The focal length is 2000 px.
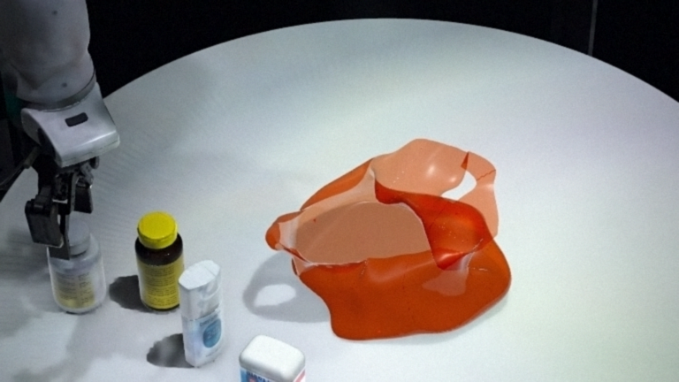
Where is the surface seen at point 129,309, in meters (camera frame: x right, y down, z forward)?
(-0.222, 0.125, 2.117)

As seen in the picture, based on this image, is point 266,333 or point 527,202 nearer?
point 266,333

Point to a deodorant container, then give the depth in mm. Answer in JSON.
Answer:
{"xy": [197, 353], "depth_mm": 2043}

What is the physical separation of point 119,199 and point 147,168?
57 millimetres

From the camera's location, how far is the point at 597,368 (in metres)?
2.053

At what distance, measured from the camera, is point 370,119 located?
2325 millimetres

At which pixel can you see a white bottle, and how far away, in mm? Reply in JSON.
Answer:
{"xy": [86, 272], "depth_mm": 2071}

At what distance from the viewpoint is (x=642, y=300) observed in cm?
212.0

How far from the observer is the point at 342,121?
2.323m

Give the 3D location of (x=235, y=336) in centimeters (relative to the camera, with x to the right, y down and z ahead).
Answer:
(-10.8, 15.2, 208.8)

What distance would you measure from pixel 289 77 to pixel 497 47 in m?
0.256

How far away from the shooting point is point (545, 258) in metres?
2.164

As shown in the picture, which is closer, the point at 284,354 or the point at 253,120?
the point at 284,354

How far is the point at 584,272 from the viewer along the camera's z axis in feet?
7.050

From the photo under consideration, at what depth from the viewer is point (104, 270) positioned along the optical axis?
2157mm

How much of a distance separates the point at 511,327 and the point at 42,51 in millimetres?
587

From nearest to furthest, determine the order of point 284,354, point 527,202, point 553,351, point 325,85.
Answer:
point 284,354, point 553,351, point 527,202, point 325,85

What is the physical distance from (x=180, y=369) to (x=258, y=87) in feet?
1.443

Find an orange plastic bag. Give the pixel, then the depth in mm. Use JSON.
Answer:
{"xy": [415, 237], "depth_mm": 2186}

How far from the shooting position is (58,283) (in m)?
2.084
